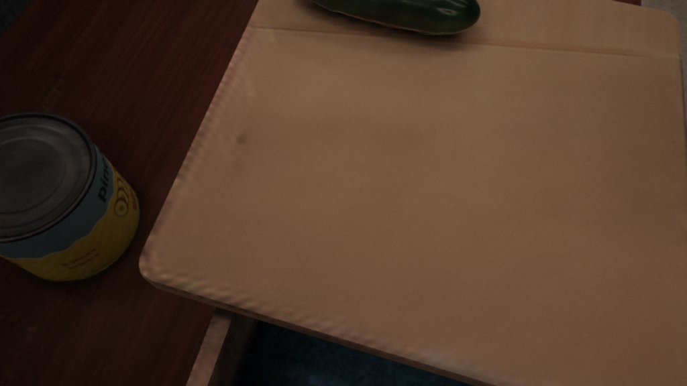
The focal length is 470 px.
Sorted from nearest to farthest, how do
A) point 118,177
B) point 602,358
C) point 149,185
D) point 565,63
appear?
1. point 602,358
2. point 565,63
3. point 118,177
4. point 149,185

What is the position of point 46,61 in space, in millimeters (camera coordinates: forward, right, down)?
(294, -186, -82)

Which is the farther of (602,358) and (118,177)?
(118,177)

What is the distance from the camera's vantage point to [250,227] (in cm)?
13.9

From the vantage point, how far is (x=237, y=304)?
12.9cm

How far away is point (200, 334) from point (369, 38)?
15.7 centimetres

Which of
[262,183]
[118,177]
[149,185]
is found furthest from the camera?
[149,185]

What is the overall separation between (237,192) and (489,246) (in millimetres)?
76

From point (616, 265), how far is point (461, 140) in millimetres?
57

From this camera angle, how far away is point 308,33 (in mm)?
171

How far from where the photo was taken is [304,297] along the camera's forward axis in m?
0.130

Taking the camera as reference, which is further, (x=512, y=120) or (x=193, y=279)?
(x=512, y=120)

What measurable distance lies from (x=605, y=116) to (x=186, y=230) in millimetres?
140

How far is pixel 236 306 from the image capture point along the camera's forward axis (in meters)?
0.129

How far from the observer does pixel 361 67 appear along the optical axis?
16.4 cm

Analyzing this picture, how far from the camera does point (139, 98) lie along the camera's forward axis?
28.4cm

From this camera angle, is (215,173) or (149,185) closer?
(215,173)

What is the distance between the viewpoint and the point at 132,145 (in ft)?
0.885

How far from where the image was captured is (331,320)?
0.127 metres

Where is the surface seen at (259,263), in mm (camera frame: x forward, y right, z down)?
(134, -24, 20)

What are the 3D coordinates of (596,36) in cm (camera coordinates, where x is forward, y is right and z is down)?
(17.2, 9.3, -5.7)

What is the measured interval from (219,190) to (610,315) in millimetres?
117

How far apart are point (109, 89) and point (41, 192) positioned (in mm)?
111
